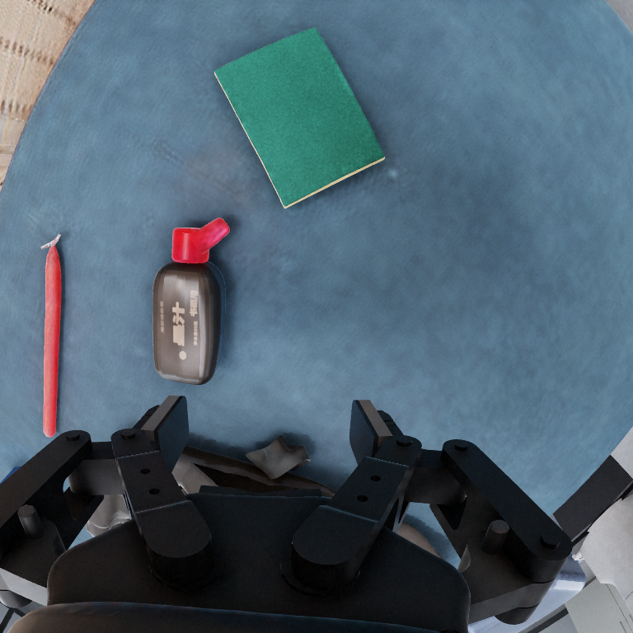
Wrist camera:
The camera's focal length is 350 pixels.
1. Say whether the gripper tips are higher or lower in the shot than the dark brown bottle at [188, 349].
lower
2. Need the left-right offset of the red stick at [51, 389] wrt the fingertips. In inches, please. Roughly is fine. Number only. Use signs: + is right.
-8
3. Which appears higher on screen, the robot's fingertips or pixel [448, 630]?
the robot's fingertips
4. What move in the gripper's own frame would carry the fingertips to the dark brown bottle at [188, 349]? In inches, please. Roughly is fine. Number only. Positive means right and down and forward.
[-2, +0, +3]
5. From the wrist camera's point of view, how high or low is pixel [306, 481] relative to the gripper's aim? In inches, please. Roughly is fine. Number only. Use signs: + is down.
+4
